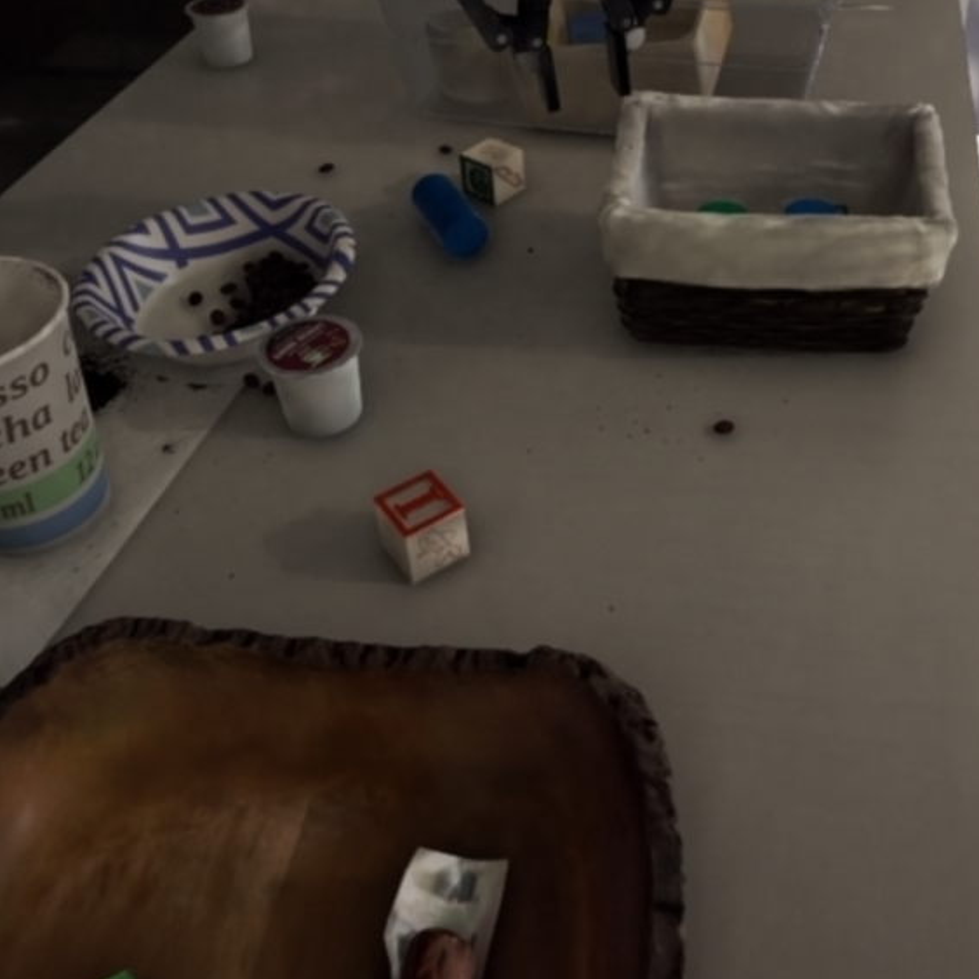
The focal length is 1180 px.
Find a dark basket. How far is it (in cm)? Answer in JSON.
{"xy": [818, 148], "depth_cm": 70.1}
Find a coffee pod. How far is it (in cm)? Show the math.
Location: (329, 362)
Endpoints: (309, 315), (309, 436)
Apparent size = 436 - 315 = 121 px
Real size: about 6.1 cm
Distance from the camera = focal length * real size / apparent size = 1180 * 6.1 / 121 = 59.5 cm
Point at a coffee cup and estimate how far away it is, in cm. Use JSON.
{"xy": [0, 463], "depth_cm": 48.7}
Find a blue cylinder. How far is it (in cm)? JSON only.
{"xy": [456, 230], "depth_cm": 70.6}
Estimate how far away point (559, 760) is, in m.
0.406
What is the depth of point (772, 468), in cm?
56.9
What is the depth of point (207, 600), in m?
0.509
